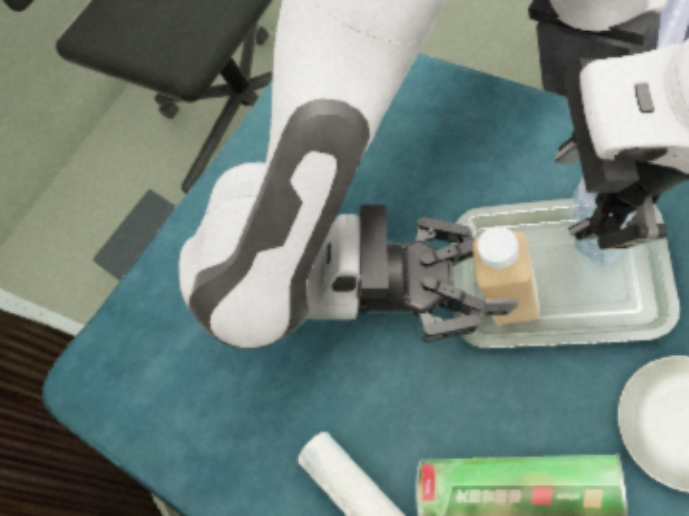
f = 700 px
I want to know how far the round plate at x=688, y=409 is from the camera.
Seen from the camera, the round plate at x=688, y=409 lies at a depth of 71.0 cm.

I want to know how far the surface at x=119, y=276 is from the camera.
Seen from the camera, the surface at x=119, y=276 lies at a depth of 179.9 cm.

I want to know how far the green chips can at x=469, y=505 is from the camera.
Seen from the camera, the green chips can at x=469, y=505 lies at a depth of 68.5 cm.

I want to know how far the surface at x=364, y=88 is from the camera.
Seen from the camera, the surface at x=364, y=88 lies at a depth of 48.5 cm.

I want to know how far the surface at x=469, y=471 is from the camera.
Seen from the camera, the surface at x=469, y=471 lies at a depth of 69.9 cm.

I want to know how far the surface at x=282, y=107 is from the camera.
Seen from the camera, the surface at x=282, y=107 lies at a depth of 49.6 cm.

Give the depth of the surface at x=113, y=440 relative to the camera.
Along the camera's viewing axis, the surface at x=113, y=440 is 90.7 cm out.

